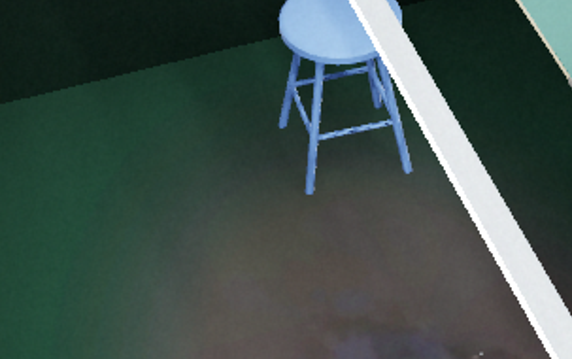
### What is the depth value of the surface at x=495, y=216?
255 cm.

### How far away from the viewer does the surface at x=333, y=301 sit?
525 cm.

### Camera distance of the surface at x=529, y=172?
555 cm.

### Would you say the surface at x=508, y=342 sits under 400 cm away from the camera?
No.

